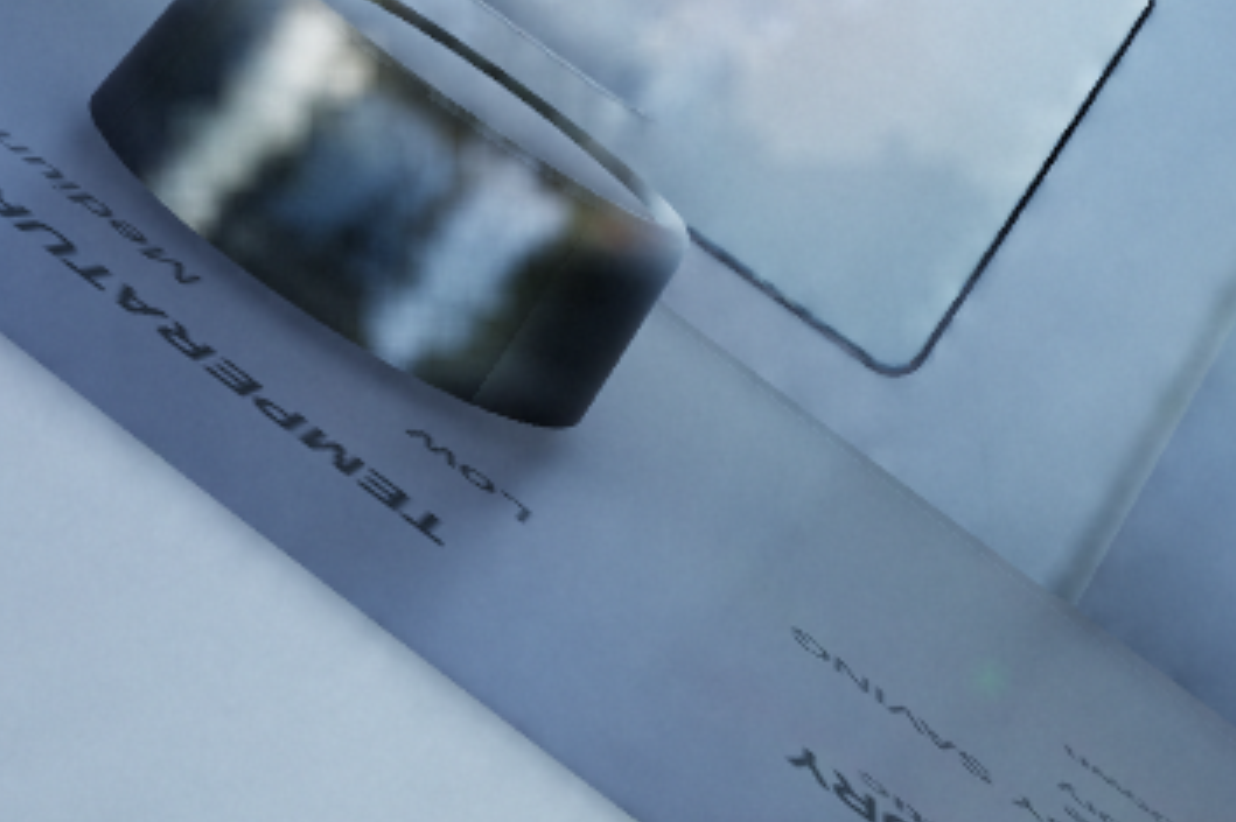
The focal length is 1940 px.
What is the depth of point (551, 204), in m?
0.155
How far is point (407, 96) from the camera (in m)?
0.150
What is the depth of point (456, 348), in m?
0.154
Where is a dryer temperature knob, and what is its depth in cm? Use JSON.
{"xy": [320, 68], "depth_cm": 15.0}
